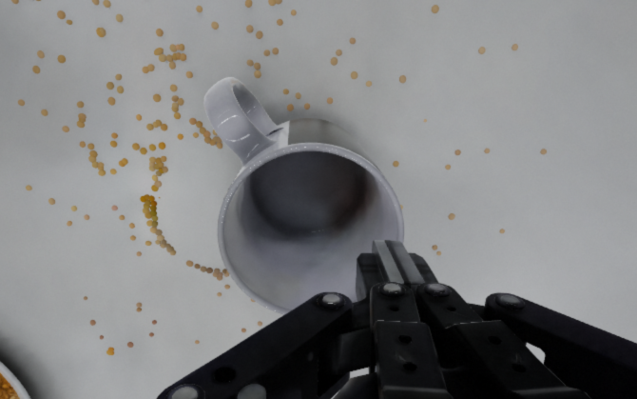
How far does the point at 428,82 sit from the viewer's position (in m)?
0.28

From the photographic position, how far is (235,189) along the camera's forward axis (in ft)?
0.62

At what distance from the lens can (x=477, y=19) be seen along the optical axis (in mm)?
268

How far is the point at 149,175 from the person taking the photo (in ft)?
0.95

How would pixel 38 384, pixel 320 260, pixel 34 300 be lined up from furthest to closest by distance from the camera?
pixel 38 384, pixel 34 300, pixel 320 260

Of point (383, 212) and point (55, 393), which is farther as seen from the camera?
point (55, 393)

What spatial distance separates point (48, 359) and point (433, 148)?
0.34 meters

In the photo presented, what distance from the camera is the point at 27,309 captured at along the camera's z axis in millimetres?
318

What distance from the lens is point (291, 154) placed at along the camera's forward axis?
281 mm

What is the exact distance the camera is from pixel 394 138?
0.29 m

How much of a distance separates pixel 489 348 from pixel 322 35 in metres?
0.22

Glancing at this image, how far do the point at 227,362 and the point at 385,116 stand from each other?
0.22m

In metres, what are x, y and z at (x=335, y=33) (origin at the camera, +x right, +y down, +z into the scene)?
(0.010, -0.104, 0.267)

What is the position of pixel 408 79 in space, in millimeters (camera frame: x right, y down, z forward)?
(58, -78, 277)

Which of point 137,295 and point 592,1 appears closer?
point 592,1

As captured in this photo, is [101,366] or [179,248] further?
[101,366]

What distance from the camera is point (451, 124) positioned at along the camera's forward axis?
0.942 ft

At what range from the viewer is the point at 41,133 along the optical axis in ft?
0.92

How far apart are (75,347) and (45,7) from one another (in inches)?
9.72

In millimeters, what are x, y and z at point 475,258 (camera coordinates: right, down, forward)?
(117, 44, 318)

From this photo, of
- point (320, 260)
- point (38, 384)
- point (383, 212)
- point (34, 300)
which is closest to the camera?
point (383, 212)

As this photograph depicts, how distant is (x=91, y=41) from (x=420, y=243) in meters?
0.26

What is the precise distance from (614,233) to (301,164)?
0.771 feet
